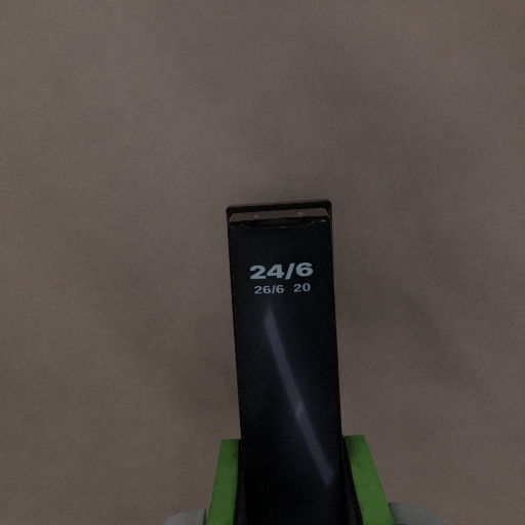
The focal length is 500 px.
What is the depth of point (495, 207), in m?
0.216
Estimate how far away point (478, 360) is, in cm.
23.5
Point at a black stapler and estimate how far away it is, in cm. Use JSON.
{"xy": [277, 466], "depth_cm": 13.6}
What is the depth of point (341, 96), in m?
0.205
